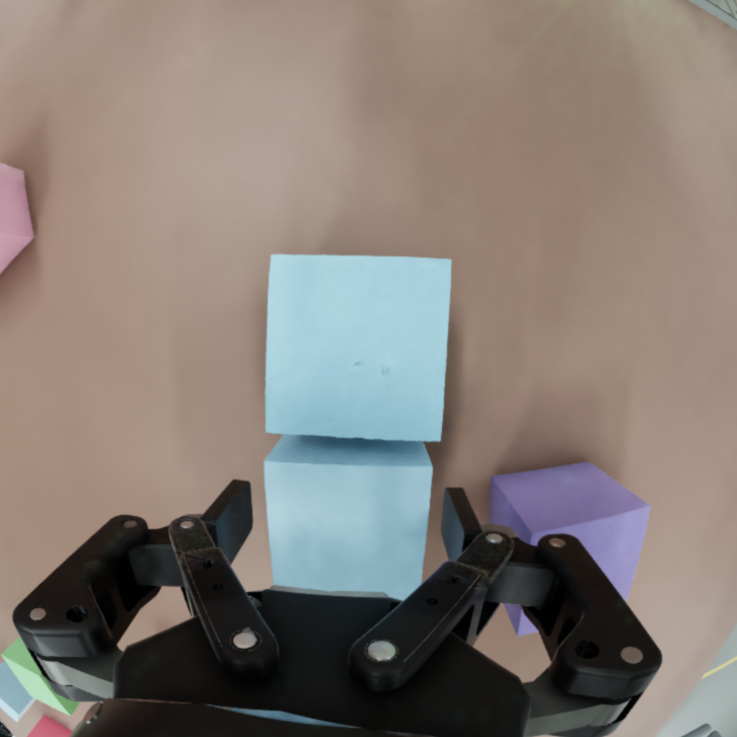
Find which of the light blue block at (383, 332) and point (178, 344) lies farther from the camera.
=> Point (178, 344)
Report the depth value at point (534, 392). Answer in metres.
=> About 0.185 m
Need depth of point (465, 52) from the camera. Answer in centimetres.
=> About 16.1 cm
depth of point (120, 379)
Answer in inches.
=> About 7.4 in
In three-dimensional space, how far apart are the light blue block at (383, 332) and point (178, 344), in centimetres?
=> About 12.0 cm
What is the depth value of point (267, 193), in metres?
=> About 0.174 m
